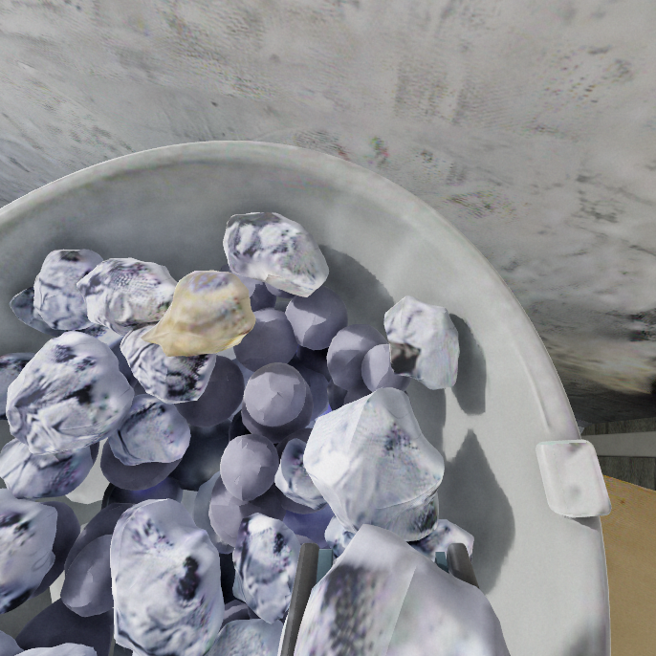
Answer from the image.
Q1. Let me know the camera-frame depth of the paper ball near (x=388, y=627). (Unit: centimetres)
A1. 7.1 centimetres

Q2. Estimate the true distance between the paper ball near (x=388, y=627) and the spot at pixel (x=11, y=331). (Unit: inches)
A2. 9.6 inches

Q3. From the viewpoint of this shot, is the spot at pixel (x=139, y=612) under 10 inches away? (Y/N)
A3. Y

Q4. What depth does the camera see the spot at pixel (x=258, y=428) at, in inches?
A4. 8.9 inches

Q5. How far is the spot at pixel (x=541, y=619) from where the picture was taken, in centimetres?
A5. 15.0 centimetres

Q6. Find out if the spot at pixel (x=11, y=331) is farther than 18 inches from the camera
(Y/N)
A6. N

